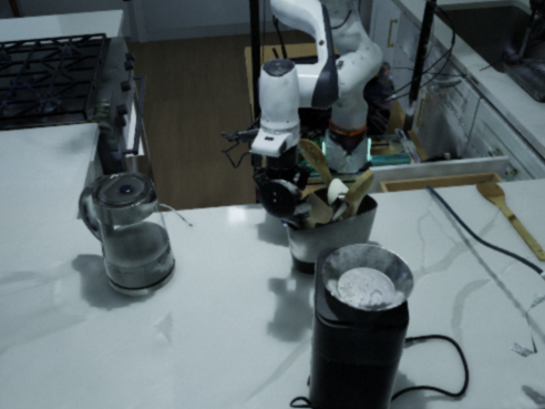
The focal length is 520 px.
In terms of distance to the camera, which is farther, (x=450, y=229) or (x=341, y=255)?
(x=450, y=229)

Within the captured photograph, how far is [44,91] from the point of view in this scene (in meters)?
1.926

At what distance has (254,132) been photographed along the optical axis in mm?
1229

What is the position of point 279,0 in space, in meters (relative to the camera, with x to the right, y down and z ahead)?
(0.016, -0.479, 1.228)

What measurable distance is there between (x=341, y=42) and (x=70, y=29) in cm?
150.8

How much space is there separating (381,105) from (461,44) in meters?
0.609

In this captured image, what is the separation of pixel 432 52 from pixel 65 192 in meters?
1.665

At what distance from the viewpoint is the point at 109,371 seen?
988mm

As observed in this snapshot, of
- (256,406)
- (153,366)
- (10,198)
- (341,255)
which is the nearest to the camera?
(341,255)

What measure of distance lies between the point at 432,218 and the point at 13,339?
100.4 cm

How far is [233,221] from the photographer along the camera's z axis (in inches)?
52.34

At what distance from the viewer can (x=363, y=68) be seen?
1.516 metres

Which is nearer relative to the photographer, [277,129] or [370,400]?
[370,400]

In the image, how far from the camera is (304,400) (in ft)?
3.001

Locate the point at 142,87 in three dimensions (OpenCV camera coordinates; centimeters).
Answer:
(-57.8, -52.1, 228.8)

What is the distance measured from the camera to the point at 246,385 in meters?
0.966

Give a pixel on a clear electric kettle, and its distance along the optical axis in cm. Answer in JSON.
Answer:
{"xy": [125, 227], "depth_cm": 102.5}

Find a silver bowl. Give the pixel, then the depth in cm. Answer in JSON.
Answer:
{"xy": [383, 282], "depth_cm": 82.3}

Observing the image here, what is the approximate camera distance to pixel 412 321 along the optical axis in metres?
1.078
